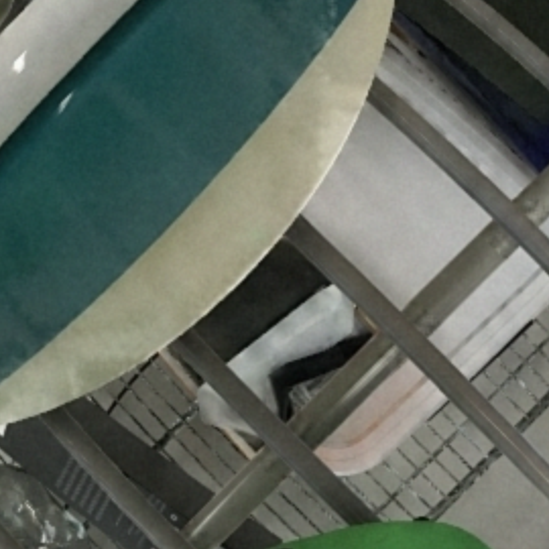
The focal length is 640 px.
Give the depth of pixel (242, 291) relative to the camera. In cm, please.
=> 43.6 cm
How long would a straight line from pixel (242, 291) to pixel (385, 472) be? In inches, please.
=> 16.5 in
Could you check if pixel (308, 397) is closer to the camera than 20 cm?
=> no
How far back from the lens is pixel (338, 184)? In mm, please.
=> 514 mm
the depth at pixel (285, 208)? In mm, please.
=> 66 mm
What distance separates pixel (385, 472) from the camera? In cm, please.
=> 75.1 cm
